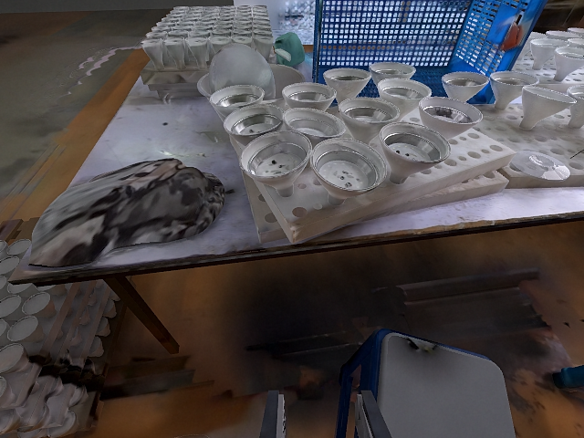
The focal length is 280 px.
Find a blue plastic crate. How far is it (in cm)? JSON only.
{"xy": [504, 40], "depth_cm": 85.2}
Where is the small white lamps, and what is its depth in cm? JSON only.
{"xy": [190, 26], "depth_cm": 94.5}
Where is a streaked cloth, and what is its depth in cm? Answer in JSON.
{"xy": [176, 213], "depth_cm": 50.4}
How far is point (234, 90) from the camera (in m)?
0.646
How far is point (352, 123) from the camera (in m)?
0.526
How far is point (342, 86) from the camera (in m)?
0.657
